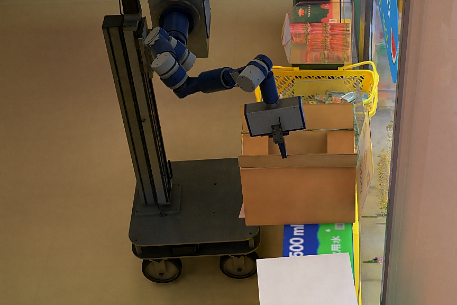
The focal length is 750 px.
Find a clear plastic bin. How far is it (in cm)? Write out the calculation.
Position in the image: (334, 53)
Edges: (281, 32), (353, 32)
Size in pixels = 353 − 281 = 72 px
Physical size ≈ 31.4 cm
Distance = focal length × physical size ÷ size in pixels = 750 × 31.4 ÷ 72 = 327.1 cm
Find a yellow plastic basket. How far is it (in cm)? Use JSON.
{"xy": [371, 74], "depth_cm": 308.5}
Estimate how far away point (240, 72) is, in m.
1.92
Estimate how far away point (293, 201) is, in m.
2.35
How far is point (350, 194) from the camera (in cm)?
232.4
